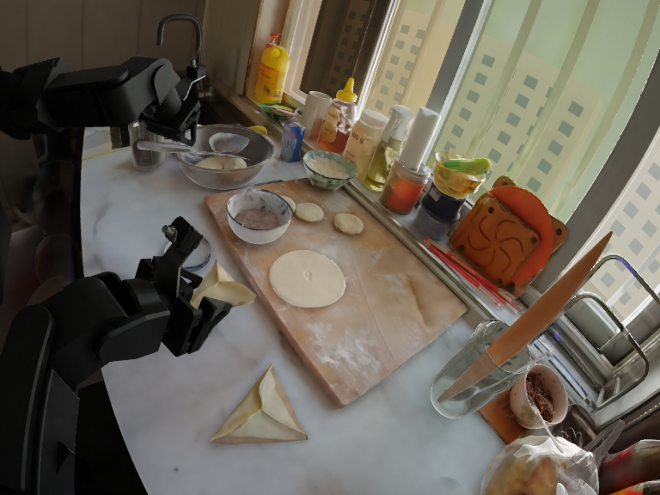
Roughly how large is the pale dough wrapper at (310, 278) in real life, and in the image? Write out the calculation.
Physical span ≈ 12.4 cm
Edges: (269, 278), (344, 278)
Span in pixels = 344 − 269 = 75 px
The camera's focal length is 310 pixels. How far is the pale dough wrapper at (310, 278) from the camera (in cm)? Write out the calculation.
Depth = focal length × physical span / span in pixels = 310 × 12.4 / 75 = 51.3 cm
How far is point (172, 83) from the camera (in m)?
0.364
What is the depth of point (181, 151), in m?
0.581
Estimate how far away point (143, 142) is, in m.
0.523
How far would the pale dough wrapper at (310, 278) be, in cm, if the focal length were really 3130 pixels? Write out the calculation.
Depth = focal length × physical span / span in pixels = 3130 × 12.4 / 75 = 517.5 cm
